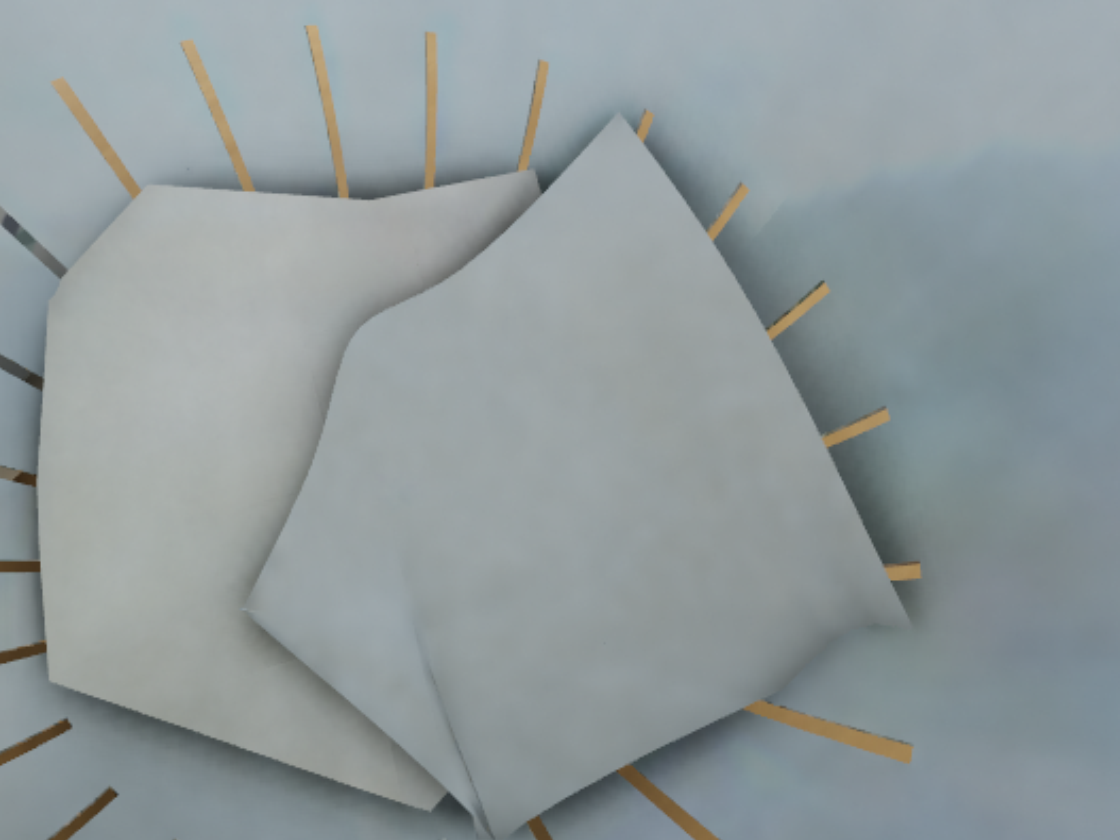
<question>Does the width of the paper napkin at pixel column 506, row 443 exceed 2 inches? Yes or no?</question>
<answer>Yes.</answer>
